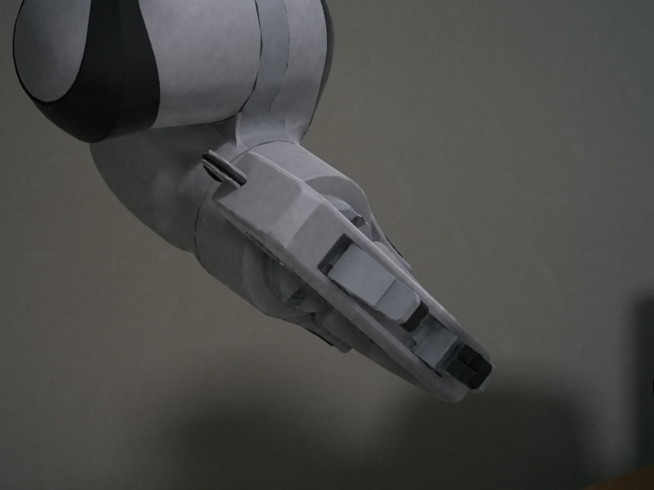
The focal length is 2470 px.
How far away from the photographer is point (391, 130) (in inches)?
103.81

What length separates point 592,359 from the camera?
7.807 ft

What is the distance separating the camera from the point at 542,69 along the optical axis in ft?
8.854

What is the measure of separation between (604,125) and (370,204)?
27.4 centimetres

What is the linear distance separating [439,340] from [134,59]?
222 mm

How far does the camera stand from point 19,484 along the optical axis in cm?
229.9

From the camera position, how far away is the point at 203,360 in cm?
240.4

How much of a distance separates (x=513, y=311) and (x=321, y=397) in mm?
218

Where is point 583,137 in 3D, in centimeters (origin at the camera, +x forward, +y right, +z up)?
(261.4, 27.2, 11.4)

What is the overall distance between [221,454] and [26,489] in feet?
0.604

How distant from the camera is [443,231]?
251.9 cm

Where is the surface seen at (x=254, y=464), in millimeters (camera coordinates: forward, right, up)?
(2302, -68, -206)

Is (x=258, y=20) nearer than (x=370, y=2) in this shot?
Yes

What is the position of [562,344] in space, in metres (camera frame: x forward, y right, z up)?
(2.396, 0.229, -0.096)

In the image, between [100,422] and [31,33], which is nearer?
[31,33]

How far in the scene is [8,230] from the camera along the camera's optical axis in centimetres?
255.2

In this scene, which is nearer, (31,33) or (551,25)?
(31,33)

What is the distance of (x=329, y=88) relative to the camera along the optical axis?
2.692 m

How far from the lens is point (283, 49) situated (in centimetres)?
134.5

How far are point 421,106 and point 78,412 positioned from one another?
1.804 feet

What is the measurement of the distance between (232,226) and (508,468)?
3.294 feet

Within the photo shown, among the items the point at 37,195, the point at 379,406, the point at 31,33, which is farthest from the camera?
the point at 37,195

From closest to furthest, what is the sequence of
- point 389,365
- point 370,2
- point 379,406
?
point 389,365 < point 379,406 < point 370,2
